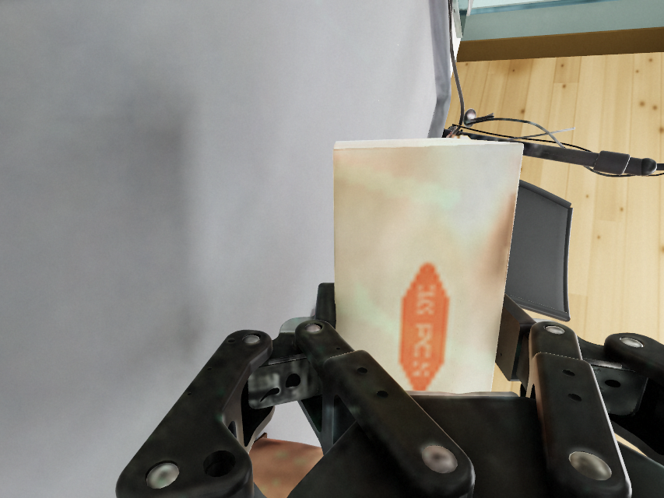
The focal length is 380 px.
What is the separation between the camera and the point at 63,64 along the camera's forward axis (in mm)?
132

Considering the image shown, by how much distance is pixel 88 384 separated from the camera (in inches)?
6.32

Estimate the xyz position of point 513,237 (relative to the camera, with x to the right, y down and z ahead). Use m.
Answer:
(0.550, -0.034, 1.201)

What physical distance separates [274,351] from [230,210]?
13.5 cm

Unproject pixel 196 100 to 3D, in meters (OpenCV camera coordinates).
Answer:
(-0.069, -0.076, 0.193)

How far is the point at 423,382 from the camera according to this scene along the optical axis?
0.149 meters

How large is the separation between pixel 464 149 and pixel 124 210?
0.457ft

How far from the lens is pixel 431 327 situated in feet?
0.467

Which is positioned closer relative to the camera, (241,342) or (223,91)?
(241,342)

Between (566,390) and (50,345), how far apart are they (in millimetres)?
170

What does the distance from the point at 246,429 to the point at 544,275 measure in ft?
3.992

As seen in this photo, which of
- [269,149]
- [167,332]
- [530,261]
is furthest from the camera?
[530,261]

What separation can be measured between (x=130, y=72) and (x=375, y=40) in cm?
32.3

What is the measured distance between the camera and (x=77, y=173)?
14.2cm

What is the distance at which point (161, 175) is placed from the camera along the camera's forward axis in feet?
0.589

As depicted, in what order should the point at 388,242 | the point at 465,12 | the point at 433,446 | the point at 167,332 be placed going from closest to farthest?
the point at 433,446, the point at 388,242, the point at 167,332, the point at 465,12

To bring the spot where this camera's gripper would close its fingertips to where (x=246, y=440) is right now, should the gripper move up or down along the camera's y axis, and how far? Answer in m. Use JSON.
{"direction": "down", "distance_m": 0.032}

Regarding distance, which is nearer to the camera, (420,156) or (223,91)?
(420,156)

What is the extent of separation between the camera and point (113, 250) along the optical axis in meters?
0.162

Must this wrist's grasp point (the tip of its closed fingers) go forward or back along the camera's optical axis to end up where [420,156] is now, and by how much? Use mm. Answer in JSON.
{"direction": "back", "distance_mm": 46}

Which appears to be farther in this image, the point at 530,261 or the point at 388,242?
the point at 530,261

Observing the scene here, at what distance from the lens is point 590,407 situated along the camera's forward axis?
82 mm

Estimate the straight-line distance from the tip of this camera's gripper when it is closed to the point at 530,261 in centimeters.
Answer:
113.8

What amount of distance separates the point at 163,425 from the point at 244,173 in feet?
0.595

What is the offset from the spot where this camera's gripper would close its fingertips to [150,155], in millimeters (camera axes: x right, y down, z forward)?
(-113, -65, 2)

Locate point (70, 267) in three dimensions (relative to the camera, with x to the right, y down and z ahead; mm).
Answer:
(-103, 7, 145)

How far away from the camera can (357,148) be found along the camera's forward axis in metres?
0.124
